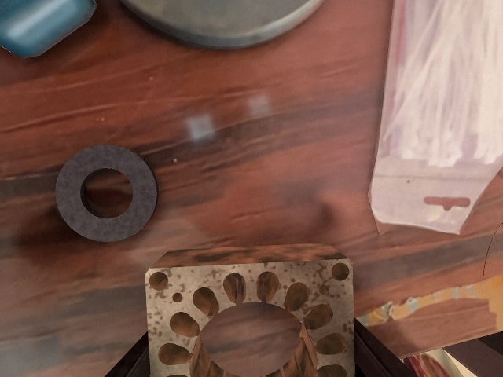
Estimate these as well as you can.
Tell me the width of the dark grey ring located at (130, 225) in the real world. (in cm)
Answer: About 5.3 cm.
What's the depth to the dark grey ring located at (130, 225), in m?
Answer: 0.113 m.
